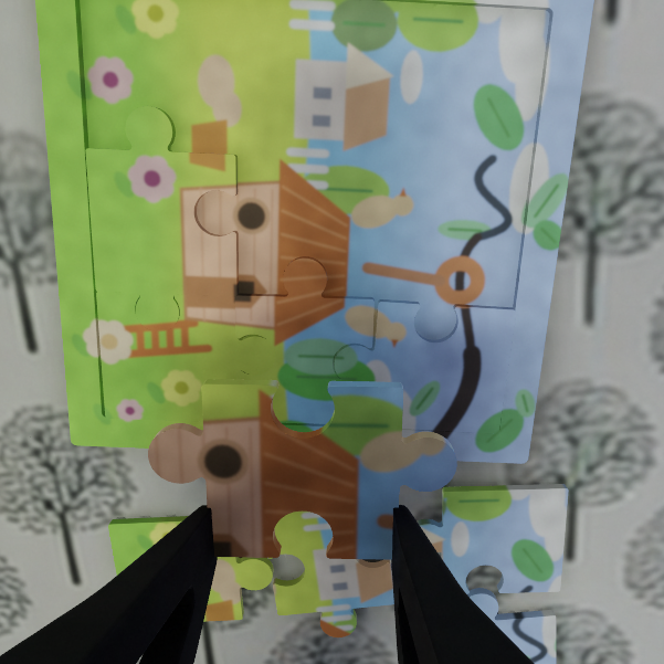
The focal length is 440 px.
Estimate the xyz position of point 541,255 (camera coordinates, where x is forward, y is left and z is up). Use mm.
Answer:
(126, -62, 23)

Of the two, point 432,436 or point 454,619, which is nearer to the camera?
point 454,619

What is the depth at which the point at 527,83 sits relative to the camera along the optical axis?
10.9 centimetres

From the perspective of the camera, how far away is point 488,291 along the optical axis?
13.3cm

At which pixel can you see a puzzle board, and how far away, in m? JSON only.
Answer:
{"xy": [427, 91], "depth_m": 0.111}

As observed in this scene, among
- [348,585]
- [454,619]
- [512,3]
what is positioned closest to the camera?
[454,619]

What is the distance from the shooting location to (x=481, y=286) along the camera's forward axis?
133 mm

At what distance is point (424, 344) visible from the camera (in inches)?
5.45

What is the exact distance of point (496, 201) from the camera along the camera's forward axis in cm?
12.2

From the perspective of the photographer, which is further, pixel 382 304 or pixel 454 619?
pixel 382 304

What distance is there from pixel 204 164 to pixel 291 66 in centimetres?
3.6

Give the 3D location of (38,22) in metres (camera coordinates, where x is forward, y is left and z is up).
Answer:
(0.107, 0.078, 0.081)

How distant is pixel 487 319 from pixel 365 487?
6.2 cm

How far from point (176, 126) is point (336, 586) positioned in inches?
6.39

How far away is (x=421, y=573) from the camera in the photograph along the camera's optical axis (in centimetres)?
8.1

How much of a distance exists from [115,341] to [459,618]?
11.6cm

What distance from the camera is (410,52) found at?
10.7cm

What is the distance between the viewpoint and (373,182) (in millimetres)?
122
